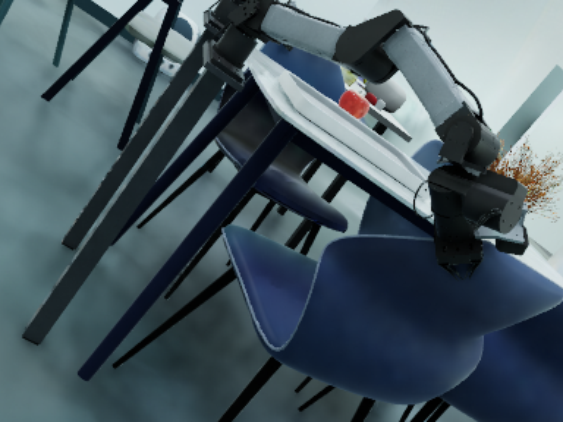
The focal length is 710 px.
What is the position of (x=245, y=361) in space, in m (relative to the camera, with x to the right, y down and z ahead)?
(-0.104, 0.437, 2.056)

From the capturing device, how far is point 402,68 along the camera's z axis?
41.67 inches

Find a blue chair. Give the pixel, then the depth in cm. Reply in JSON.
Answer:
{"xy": [409, 305], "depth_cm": 115.6}

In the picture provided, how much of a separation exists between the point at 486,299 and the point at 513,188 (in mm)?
270

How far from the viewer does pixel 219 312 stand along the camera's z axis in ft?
7.22

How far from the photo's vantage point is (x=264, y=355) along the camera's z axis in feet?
7.09

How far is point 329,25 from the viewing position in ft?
3.86

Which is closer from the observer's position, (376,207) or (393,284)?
(393,284)

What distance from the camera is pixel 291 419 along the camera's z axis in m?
1.95

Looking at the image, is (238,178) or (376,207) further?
(376,207)

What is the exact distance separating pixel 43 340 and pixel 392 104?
1.84 meters

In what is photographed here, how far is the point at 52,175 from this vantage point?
2249 millimetres

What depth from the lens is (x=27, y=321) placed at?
62.02 inches

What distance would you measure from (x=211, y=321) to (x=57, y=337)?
23.81 inches

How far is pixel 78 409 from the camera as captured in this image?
1.45 meters

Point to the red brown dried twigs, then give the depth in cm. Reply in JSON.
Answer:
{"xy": [534, 192], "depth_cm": 183.6}

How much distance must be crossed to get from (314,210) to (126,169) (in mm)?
540

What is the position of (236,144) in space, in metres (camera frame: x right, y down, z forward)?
(-0.138, -0.206, 2.178)
